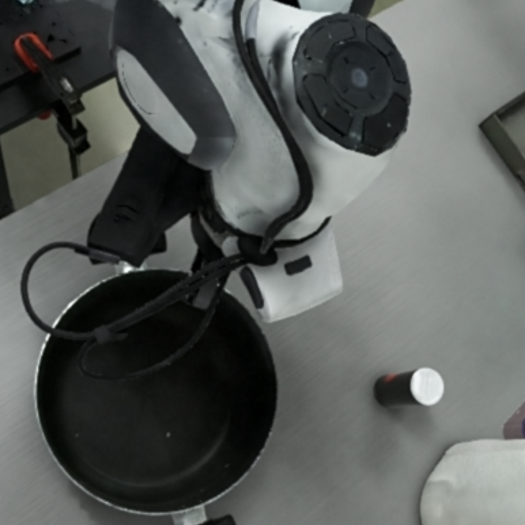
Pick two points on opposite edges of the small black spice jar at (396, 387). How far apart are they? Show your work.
Real size ~ 3.8 cm
Edge pixels: (394, 374), (400, 406)
Size in the image = sqrt((400 - 394)**2 + (406 - 374)**2) = 33 px
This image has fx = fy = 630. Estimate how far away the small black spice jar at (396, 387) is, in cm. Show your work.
Depth = focal length * real size / size in the image = 630 * 3.8 / 33 = 72.5 cm
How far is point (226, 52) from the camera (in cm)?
31.6
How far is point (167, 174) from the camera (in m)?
0.451
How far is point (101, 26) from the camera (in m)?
0.749
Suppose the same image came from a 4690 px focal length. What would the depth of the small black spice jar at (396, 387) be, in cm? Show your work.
Depth = focal length * real size / size in the image = 4690 * 3.8 / 33 = 540.1 cm
